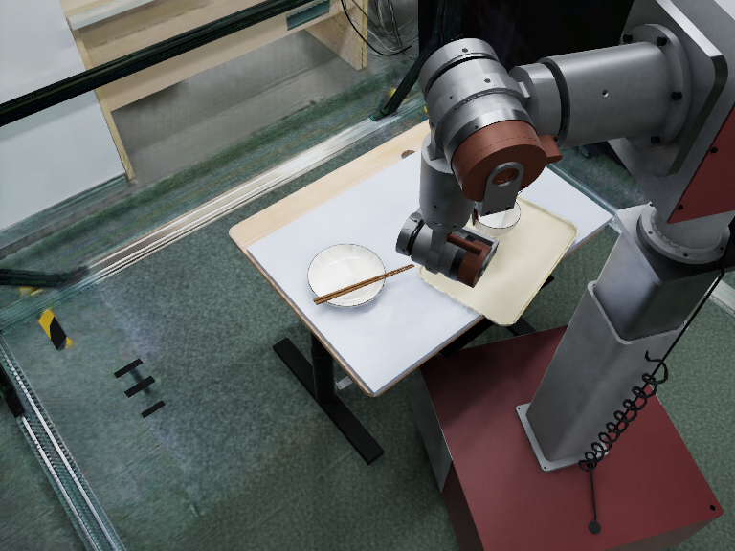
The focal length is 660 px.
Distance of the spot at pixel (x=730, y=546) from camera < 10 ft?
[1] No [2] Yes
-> 2
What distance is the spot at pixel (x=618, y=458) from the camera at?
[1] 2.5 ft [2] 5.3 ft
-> 2
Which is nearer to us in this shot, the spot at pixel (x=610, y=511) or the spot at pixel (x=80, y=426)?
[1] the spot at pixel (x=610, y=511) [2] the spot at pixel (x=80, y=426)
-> 1
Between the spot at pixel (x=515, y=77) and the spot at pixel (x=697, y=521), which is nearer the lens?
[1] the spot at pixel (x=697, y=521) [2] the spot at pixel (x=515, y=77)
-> 2
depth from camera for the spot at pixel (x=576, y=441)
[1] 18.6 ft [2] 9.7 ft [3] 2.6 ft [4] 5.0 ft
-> 4
